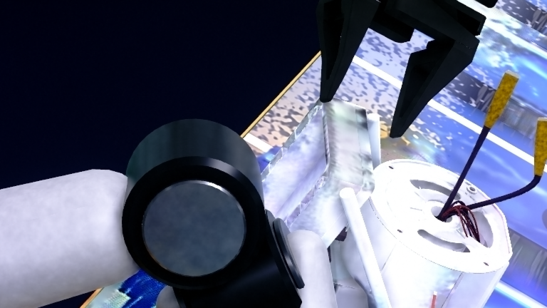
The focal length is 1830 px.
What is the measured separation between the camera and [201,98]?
2.913m

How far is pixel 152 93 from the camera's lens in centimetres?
287.2

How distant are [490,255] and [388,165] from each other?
0.343 ft

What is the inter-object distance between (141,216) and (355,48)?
1.638 ft

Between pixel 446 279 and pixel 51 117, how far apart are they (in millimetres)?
1487

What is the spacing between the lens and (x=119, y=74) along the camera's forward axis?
2879mm

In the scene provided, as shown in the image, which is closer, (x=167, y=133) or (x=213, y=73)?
(x=167, y=133)

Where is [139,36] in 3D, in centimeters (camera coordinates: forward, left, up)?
(298.8, 21.8, 19.2)

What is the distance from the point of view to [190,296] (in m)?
0.851

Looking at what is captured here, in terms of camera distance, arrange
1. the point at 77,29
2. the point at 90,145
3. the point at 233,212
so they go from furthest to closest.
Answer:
1. the point at 77,29
2. the point at 90,145
3. the point at 233,212

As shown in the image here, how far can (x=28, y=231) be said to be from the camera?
2.665 feet

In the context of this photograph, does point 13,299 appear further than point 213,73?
No

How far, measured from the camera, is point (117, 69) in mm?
2888

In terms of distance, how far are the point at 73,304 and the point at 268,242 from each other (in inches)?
62.84

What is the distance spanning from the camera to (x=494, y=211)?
1389 mm

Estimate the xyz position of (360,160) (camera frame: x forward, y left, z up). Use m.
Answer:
(1.297, -0.062, -0.004)

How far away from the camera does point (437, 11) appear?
129.9 centimetres
